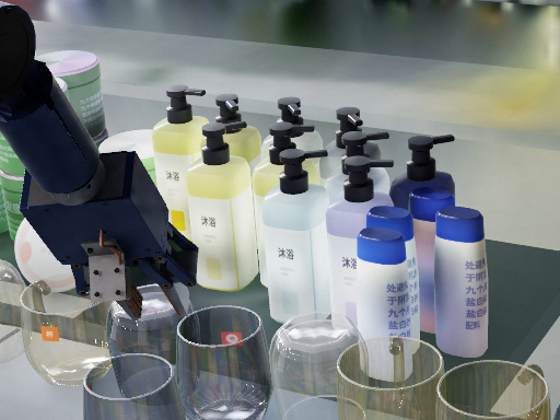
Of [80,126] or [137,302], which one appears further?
[137,302]

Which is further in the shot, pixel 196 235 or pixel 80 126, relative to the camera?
pixel 196 235

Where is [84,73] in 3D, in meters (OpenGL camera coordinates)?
(-0.238, 0.166, -1.698)

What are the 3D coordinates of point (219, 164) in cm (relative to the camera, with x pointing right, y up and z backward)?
(-6.5, 4.9, -149.7)

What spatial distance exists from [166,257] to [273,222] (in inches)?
15.59

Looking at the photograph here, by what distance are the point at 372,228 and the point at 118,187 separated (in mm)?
408

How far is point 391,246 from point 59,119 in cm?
47.5

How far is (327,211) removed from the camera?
1389 millimetres

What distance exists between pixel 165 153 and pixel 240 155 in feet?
0.342

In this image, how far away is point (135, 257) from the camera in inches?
40.03

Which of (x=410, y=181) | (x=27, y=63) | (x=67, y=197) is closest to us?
(x=27, y=63)

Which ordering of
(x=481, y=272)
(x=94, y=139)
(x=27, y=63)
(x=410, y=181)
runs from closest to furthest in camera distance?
(x=27, y=63) → (x=481, y=272) → (x=410, y=181) → (x=94, y=139)

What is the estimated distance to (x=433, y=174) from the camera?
142.2 cm

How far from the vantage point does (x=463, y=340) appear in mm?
1365

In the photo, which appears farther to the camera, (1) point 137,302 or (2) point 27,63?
(1) point 137,302

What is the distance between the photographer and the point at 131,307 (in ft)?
3.633

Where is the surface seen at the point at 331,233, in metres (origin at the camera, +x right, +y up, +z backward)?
(0.052, -0.023, -1.389)

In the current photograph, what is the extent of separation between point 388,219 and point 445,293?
9.6 cm

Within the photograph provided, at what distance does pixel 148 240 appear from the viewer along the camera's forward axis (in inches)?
39.14

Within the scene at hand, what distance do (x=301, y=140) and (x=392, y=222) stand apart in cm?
25.7

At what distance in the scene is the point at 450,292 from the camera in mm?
1350

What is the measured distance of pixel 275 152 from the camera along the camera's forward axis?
1.481m

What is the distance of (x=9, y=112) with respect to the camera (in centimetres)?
86.6
